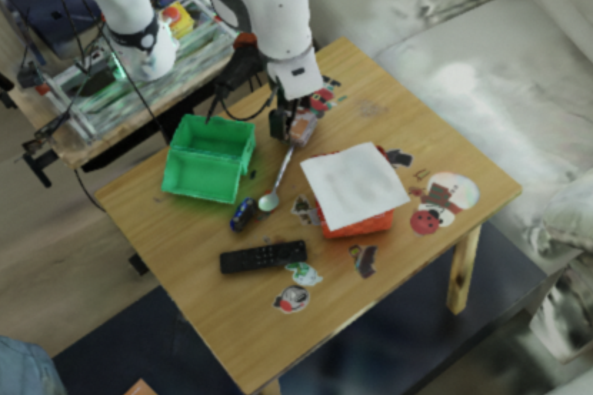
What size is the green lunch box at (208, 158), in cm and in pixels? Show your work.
Actual size ≈ 16.0 cm
Edges: (201, 198), (218, 115)
Size in the image = √((218 - 201)² + (198 - 115)²) = 85 px
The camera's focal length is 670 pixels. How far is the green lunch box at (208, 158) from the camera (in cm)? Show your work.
Distance from the camera = focal length · actual size / size in the image = 670 · 16.0 / 85 = 126.1 cm
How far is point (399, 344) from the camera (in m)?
1.637
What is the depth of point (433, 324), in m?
1.654
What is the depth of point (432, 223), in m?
1.174
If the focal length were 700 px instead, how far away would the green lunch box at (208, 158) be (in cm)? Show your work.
Distance from the camera = focal length · actual size / size in the image = 700 · 16.0 / 85 = 131.8 cm
